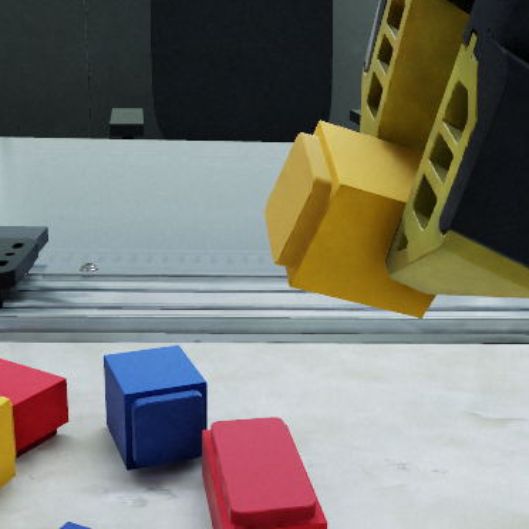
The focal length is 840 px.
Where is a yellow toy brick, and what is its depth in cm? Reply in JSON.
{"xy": [359, 211], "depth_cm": 19.8}
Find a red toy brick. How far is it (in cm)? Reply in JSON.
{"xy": [238, 478], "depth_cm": 26.9}
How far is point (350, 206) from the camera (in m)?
0.20
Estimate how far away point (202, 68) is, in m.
2.10
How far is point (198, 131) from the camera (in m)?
2.12
